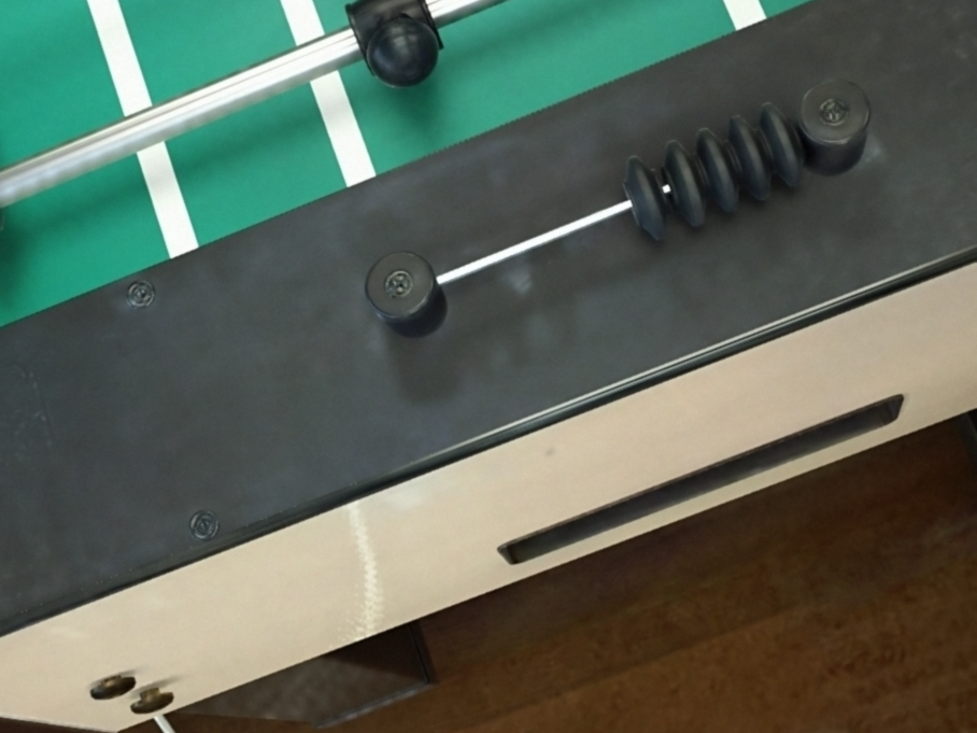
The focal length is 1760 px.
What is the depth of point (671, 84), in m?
0.67
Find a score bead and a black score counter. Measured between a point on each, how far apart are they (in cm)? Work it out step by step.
Score bead: at (654, 203), depth: about 62.5 cm
Black score counter: at (408, 297), depth: about 63.4 cm
Difference across the image: about 9.4 cm
Depth difference = 63.4 - 62.5 = 0.9 cm
Straight-line distance = sqrt(difference across the image^2 + depth difference^2) = sqrt(9.4^2 + 0.9^2) = 9.4 cm
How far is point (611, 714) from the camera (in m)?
1.47
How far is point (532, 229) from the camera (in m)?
0.67
